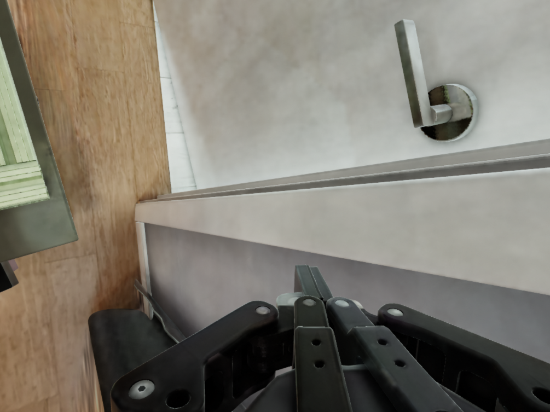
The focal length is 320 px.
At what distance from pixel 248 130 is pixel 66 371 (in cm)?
90.3

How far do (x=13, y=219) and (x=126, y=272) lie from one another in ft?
2.60

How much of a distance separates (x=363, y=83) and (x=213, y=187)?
1.179ft

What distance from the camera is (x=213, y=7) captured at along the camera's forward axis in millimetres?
764

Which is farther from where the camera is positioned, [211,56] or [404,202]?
[211,56]

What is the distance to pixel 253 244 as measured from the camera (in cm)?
42.8

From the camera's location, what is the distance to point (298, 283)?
0.15 m

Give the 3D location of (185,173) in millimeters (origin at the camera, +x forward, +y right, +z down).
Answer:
(1158, -332, -121)

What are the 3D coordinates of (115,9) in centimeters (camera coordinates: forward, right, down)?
(102.5, -53.6, -66.1)

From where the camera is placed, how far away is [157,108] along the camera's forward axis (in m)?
1.10

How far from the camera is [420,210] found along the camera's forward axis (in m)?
0.20

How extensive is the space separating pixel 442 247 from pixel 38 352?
3.759 feet

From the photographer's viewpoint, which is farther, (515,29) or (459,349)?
(515,29)

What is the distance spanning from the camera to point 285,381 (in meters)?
0.09

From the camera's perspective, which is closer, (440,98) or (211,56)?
(440,98)

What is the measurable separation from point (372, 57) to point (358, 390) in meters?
0.46

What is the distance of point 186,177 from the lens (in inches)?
45.67

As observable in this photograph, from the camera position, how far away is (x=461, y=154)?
248mm

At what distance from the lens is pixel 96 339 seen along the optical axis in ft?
2.68

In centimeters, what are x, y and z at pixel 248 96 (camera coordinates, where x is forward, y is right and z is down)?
(73.5, -6.3, -25.9)

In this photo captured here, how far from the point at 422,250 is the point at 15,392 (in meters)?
1.18

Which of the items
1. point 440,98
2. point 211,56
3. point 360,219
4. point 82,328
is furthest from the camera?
point 82,328

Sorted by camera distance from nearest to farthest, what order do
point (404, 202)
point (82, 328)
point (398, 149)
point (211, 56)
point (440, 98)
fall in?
point (404, 202), point (440, 98), point (398, 149), point (211, 56), point (82, 328)
